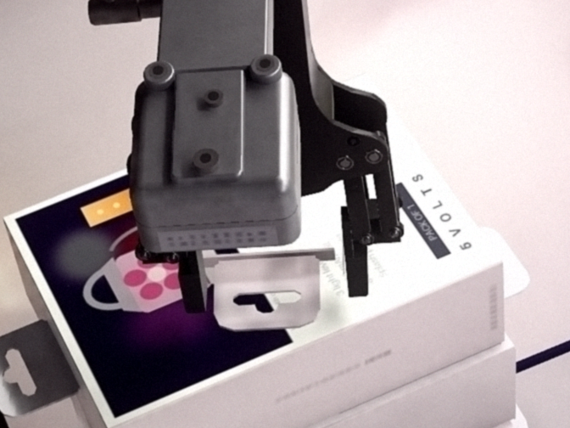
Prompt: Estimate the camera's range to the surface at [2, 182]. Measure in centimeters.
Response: 107.1 centimetres

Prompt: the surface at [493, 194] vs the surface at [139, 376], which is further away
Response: the surface at [493, 194]

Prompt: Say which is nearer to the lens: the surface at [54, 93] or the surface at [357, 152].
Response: the surface at [357, 152]

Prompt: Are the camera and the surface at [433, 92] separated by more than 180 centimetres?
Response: no

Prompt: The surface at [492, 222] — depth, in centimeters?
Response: 102.1 centimetres

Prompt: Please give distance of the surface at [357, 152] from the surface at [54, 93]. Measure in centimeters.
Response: 46.8 centimetres

